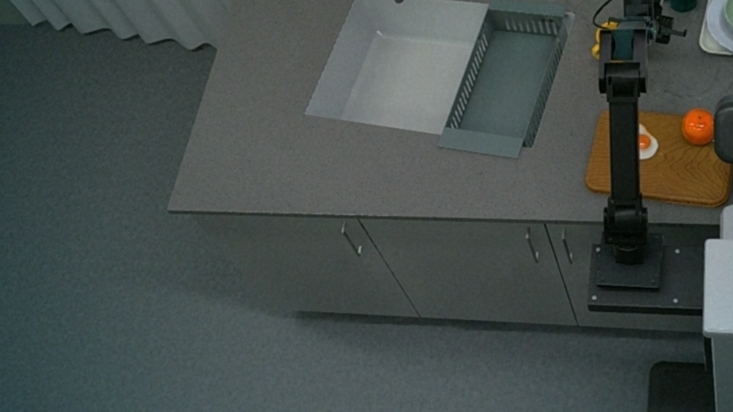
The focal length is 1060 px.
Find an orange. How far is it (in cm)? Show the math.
Location: (692, 129)
Opposite edges: (697, 144), (698, 109)
Size in pixels = sqrt((698 - 697)^2 + (144 - 109)^2) = 35 px
True size: about 7.5 cm
Distance from the camera = focal length * true size / size in pixels = 1060 * 7.5 / 35 = 227.1 cm
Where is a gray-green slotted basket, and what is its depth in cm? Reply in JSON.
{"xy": [529, 76], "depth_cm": 264.1}
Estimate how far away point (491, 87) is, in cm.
265.3
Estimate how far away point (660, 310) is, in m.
2.037
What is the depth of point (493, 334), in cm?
304.2
